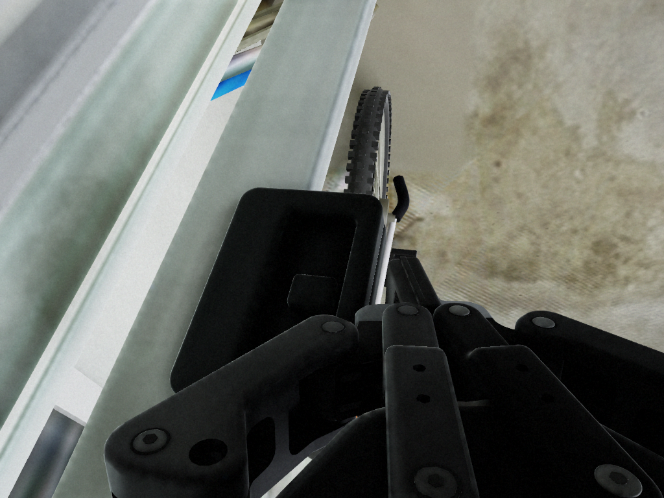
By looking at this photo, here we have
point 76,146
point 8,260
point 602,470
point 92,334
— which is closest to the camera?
point 602,470

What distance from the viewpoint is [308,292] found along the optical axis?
167mm

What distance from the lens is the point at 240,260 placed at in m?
0.175

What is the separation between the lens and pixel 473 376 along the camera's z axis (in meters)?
0.103

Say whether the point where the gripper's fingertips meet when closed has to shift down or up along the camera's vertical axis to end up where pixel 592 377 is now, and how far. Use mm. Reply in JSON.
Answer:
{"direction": "down", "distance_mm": 17}

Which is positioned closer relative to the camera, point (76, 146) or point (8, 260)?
point (8, 260)

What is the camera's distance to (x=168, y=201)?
3.361 ft

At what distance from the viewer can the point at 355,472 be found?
80 millimetres

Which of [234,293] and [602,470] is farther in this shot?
[234,293]

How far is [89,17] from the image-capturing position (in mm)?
201

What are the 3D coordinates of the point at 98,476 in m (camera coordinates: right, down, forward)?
(-0.068, 0.067, 0.152)

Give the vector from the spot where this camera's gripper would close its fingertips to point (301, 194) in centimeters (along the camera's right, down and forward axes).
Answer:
(-3.4, -3.1, 1.8)

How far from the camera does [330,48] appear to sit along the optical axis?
260 millimetres

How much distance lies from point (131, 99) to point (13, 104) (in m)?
0.044

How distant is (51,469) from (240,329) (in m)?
0.814

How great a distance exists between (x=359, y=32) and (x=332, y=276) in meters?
0.151

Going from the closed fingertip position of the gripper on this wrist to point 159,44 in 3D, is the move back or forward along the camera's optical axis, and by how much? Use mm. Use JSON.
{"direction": "forward", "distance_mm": 50}

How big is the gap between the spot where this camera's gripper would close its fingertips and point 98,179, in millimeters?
117

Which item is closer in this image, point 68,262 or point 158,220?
point 68,262

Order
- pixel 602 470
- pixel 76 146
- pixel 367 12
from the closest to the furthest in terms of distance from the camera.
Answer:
pixel 602 470 → pixel 76 146 → pixel 367 12

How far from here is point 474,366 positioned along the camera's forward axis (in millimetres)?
102

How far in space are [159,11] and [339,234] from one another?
12.5 centimetres

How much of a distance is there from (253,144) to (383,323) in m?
0.132

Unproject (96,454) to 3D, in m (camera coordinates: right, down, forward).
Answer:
(-0.071, 0.062, 0.156)

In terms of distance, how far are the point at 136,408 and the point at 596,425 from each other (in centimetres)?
13.3

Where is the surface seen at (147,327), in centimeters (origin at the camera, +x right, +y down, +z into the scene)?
(-6.4, 2.7, 17.9)

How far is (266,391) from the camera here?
3.88 inches
